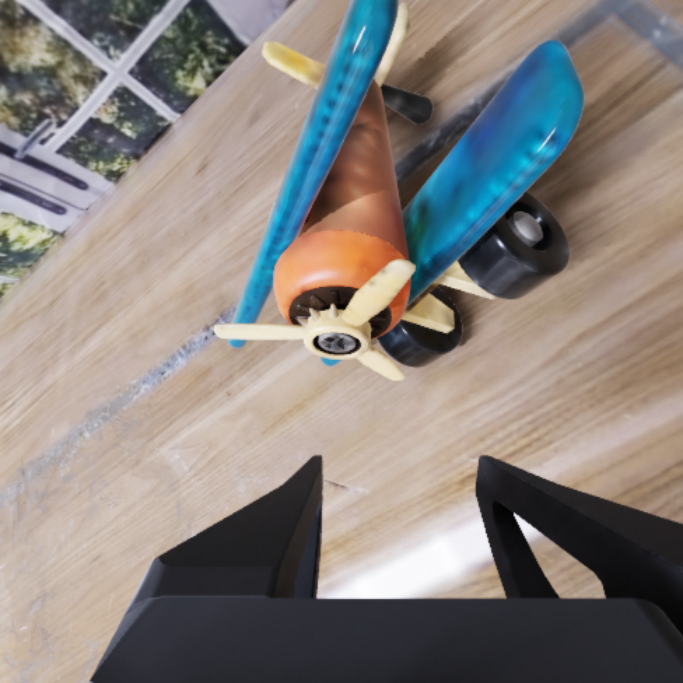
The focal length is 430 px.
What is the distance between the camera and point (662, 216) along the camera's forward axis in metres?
0.288

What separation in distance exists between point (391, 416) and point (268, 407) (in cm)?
12.0

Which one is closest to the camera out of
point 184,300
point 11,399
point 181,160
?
point 184,300

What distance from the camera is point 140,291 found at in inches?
19.52

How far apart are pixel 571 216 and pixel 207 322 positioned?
13.41 inches

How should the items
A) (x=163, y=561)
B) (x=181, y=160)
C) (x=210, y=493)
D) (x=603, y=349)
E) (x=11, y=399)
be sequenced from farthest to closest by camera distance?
(x=11, y=399) > (x=181, y=160) > (x=210, y=493) > (x=603, y=349) > (x=163, y=561)

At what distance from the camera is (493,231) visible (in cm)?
21.3

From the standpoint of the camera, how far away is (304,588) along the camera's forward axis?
0.106 metres

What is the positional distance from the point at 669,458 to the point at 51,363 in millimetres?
641

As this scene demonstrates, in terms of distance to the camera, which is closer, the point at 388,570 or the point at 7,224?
the point at 388,570

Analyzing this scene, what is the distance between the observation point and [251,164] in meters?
0.454

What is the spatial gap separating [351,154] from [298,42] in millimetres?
298

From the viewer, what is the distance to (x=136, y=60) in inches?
17.51

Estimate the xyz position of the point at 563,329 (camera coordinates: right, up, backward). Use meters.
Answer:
(0.156, 0.008, -0.302)

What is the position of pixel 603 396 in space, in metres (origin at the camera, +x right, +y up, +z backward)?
(0.174, -0.037, -0.286)

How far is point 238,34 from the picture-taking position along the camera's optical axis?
470mm

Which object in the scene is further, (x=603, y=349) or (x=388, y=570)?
(x=388, y=570)

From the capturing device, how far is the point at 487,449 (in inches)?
12.22

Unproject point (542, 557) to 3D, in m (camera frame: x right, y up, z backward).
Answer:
(0.133, -0.144, -0.285)

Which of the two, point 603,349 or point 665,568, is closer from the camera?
point 665,568

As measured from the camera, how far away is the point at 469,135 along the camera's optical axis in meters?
0.217

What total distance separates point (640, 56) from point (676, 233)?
0.136 m

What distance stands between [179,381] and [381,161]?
1.023 ft
